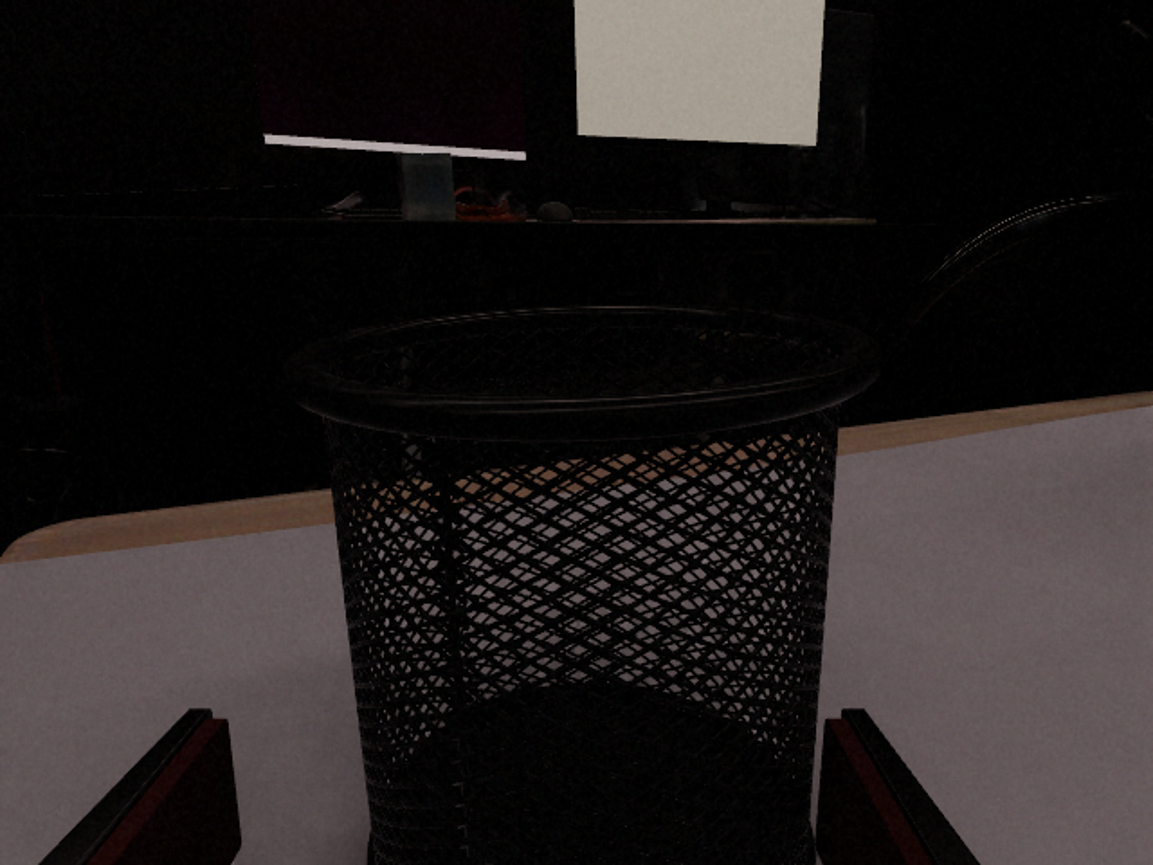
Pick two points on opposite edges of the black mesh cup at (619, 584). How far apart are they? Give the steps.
Real size ≈ 6.9 cm
Endpoints: (342, 584), (826, 584)
Size in the image = 826 − 342 = 484 px
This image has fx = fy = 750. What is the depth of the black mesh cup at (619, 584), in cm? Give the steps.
Depth = focal length × real size / size in the image = 750 × 6.9 / 484 = 10.7 cm
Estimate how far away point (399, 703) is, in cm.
10.4
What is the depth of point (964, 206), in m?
1.414
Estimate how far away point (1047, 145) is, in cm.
130.1
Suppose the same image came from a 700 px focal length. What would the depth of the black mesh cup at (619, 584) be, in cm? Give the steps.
Depth = focal length × real size / size in the image = 700 × 6.9 / 484 = 10.0 cm
